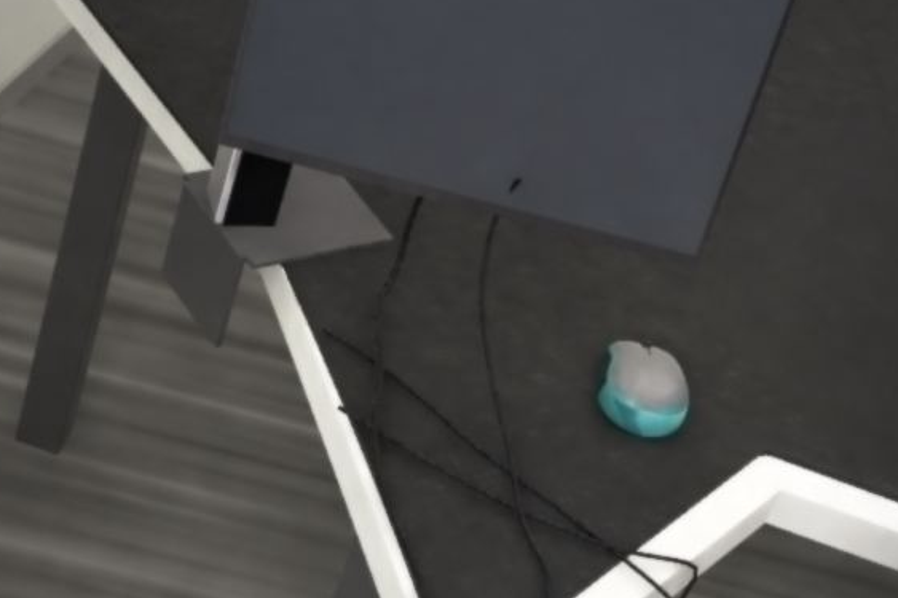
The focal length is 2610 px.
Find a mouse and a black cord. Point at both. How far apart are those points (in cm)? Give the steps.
Mouse: at (634, 405), depth: about 187.1 cm
Black cord: at (380, 483), depth: about 175.7 cm
Offset across the image: about 18.2 cm
Depth offset = 187.1 - 175.7 = 11.4 cm
Distance = sqrt(offset across the image^2 + depth offset^2) = sqrt(18.2^2 + 11.4^2) = 21.5 cm
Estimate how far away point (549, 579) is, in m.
1.729
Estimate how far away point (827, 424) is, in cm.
195.2
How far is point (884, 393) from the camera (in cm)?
200.3
